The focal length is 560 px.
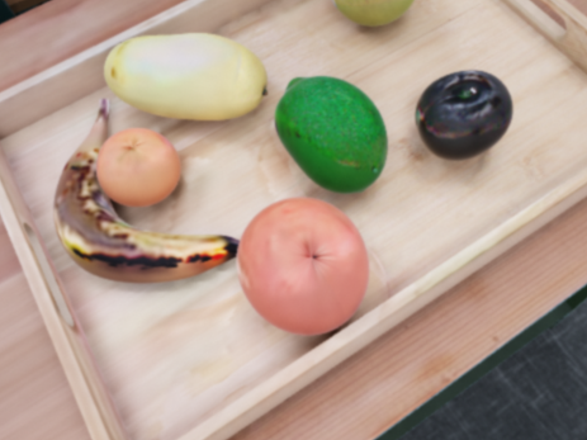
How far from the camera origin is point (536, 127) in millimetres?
389

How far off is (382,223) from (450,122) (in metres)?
0.080

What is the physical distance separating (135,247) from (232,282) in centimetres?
6.4

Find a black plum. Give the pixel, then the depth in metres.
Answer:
[484, 103], 0.332 metres

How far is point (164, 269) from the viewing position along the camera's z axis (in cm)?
35.0

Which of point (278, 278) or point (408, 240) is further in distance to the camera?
point (408, 240)

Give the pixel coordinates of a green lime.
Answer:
[323, 126]

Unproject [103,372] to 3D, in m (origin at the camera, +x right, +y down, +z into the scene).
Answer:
(-0.115, 0.092, 0.349)

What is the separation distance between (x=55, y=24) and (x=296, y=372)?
14.70 inches

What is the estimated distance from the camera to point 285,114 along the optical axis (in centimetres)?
35.0

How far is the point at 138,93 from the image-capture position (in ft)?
1.274

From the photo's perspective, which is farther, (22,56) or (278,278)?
(22,56)

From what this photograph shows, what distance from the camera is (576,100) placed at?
395 mm

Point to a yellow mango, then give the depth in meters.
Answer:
(225, 86), 0.375 meters

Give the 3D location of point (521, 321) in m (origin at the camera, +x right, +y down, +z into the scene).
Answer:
(0.139, 0.062, 0.337)

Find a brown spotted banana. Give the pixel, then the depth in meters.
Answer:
[116, 244], 0.350 meters

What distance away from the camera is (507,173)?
0.377 metres

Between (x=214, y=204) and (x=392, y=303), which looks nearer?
(x=392, y=303)

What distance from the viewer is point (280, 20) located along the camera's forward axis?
458mm

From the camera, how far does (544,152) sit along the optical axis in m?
0.380

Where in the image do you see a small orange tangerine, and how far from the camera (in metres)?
(150, 160), 0.364 metres

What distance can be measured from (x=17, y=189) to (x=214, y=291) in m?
0.164

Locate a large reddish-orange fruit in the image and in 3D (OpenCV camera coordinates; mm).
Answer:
[321, 261], at (15, 22, 292)
